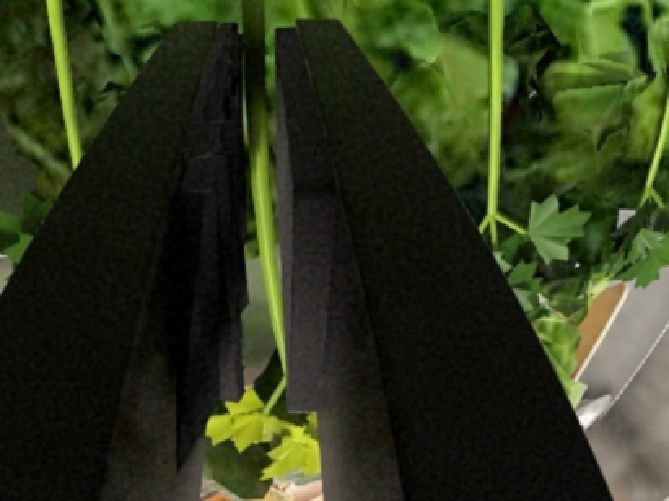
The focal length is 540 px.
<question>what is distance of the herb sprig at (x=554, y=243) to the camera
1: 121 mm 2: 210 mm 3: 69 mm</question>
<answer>1</answer>
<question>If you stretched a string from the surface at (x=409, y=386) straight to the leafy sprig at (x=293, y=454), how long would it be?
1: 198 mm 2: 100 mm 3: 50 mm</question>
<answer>2</answer>
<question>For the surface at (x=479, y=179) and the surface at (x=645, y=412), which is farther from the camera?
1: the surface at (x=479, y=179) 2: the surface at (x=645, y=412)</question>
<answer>2</answer>
